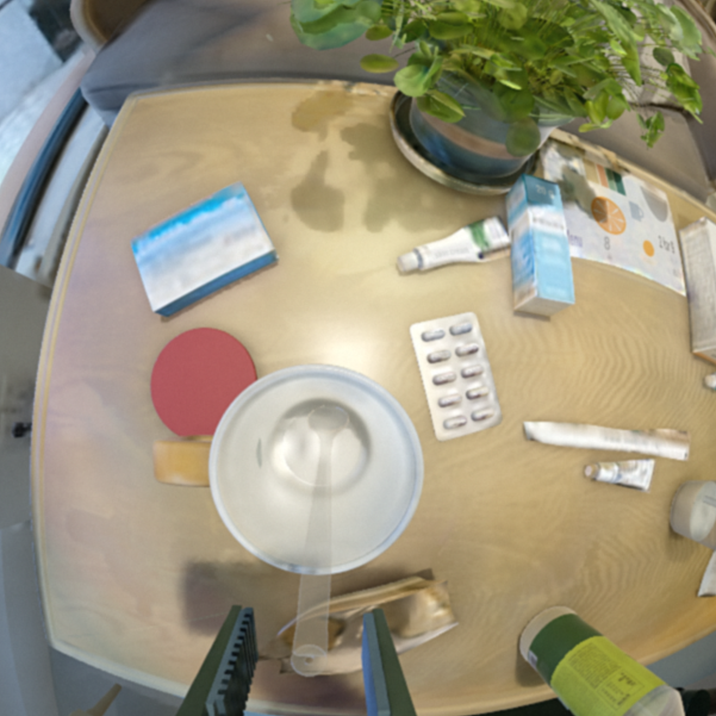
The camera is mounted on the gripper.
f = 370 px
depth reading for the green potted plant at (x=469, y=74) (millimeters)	201
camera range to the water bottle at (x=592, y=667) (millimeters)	164
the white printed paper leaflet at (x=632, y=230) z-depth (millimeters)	324
